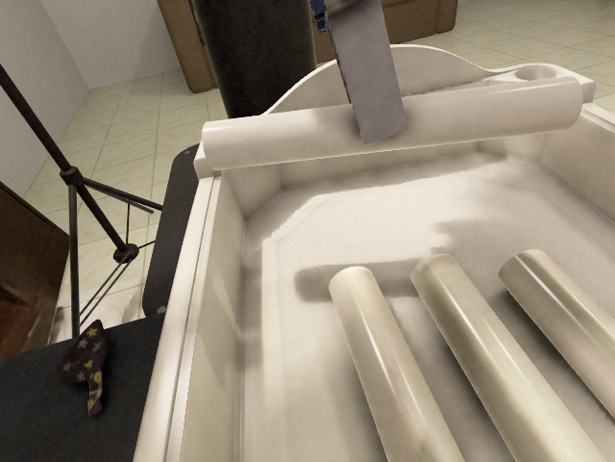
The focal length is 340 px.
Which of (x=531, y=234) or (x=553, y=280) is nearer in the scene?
(x=553, y=280)

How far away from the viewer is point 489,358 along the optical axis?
0.142 meters

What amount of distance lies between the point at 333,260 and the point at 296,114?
10.1 centimetres

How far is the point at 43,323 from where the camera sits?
93.1cm

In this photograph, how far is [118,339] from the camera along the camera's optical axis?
0.377 m

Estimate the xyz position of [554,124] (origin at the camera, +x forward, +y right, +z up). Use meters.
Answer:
(0.167, 0.121, 0.052)

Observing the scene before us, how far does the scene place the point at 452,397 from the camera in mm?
158

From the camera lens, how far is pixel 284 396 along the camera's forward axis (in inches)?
6.63

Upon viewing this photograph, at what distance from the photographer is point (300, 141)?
0.175 meters

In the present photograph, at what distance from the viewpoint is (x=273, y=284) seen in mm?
224

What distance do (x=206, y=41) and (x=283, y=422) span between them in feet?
1.611

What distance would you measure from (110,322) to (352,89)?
102.2 cm

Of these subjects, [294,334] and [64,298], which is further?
[64,298]

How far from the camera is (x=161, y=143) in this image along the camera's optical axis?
70.64 inches

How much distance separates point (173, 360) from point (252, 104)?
0.430 meters

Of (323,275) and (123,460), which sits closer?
(323,275)

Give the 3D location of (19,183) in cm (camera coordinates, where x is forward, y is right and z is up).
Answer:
(159.0, -134.4, 22.2)
